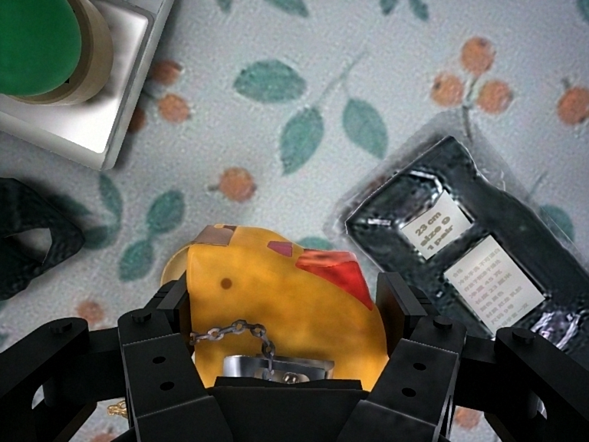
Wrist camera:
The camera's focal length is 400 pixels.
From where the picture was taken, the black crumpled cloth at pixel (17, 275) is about 26.4 cm away.
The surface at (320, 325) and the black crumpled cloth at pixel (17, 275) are 23.6 cm apart.
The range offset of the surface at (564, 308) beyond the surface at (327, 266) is 13.9 cm.
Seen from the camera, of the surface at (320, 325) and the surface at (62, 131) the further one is the surface at (62, 131).
